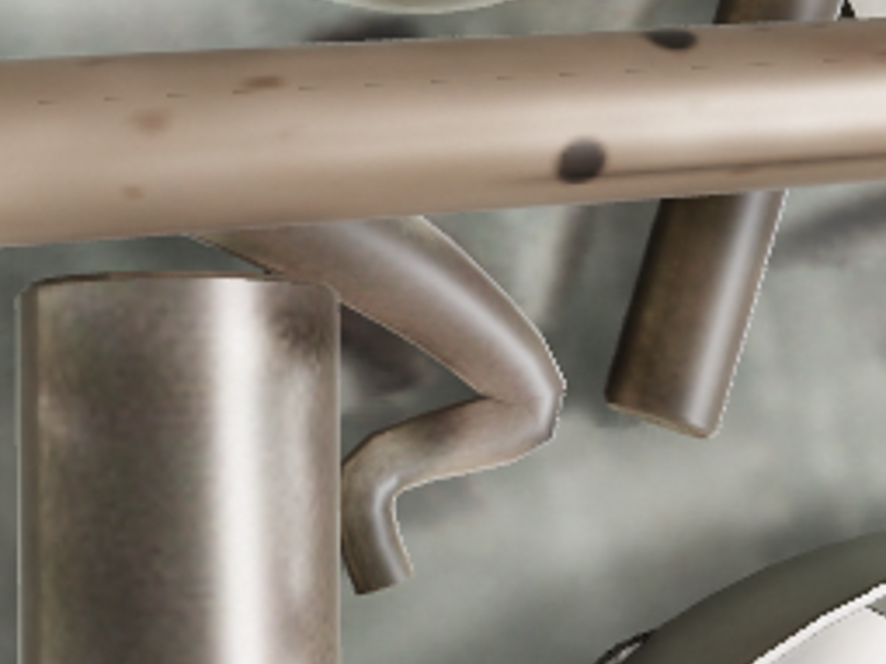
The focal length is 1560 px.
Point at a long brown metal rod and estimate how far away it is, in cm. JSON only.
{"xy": [196, 130], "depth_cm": 16.2}
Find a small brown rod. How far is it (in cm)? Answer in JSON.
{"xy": [665, 363], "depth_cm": 19.7}
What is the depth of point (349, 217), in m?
0.17
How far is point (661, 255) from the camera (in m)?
0.20
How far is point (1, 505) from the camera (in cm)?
19.5
